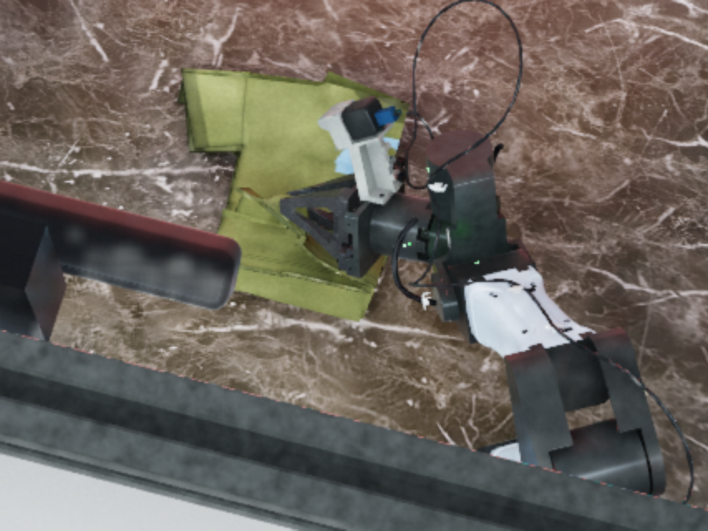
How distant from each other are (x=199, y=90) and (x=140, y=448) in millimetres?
1146

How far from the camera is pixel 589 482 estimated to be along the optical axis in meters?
0.693

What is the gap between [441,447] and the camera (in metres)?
0.695

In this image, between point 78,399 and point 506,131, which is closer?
point 78,399

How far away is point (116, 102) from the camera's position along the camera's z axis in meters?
1.847

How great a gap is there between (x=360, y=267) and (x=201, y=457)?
36.40 inches

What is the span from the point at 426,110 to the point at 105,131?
0.326 meters

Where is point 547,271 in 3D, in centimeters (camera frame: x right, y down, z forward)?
(19.1, 0.6, 180.3)

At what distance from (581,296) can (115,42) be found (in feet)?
1.770

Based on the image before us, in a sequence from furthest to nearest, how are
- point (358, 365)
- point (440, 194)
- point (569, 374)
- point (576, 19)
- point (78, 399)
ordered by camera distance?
point (576, 19), point (358, 365), point (440, 194), point (569, 374), point (78, 399)

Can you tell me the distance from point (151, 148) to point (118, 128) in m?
0.040

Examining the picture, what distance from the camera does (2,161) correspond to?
182.1cm

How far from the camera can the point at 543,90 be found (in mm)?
1869

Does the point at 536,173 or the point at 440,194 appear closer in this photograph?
the point at 440,194

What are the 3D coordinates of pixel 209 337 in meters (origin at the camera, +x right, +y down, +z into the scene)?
(-0.140, 0.070, 1.767)

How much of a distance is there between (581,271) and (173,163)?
1.377 feet

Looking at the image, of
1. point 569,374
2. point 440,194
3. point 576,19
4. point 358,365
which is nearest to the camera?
point 569,374

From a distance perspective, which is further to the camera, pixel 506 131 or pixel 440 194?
pixel 506 131

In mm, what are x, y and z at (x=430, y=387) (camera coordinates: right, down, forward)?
(73, 117, 1758)

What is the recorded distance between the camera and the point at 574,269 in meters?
1.804

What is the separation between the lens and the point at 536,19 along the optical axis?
1896 millimetres

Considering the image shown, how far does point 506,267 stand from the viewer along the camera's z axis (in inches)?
59.58

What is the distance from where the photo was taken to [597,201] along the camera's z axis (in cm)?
183.0
